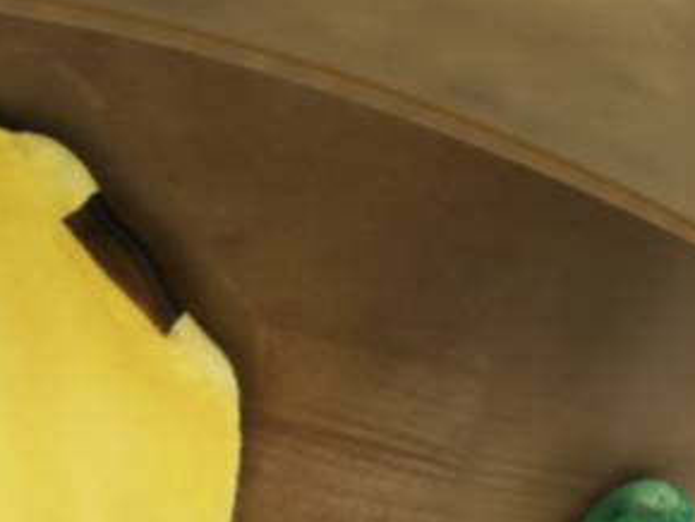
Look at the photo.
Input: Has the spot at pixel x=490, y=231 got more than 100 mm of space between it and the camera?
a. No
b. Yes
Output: b
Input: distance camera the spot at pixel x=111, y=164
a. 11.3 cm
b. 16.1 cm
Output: b
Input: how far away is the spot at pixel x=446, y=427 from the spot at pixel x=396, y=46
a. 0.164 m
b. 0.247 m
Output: a
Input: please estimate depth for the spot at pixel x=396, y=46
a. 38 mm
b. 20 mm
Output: a
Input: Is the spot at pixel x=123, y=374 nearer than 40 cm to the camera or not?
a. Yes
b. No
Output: a
